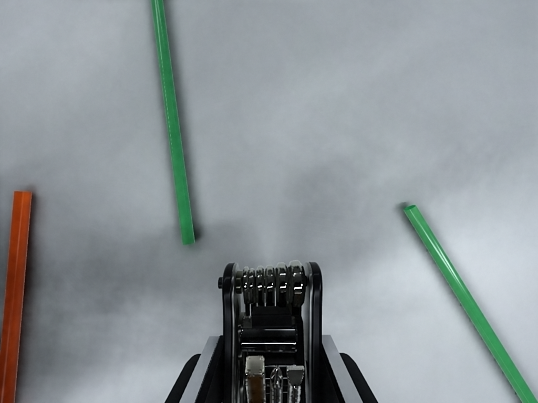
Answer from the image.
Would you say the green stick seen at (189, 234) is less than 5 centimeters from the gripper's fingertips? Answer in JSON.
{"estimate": false}

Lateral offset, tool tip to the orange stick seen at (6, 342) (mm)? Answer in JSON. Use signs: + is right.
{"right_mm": -167}

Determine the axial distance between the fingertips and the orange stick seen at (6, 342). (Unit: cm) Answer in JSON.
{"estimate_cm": 3.6}

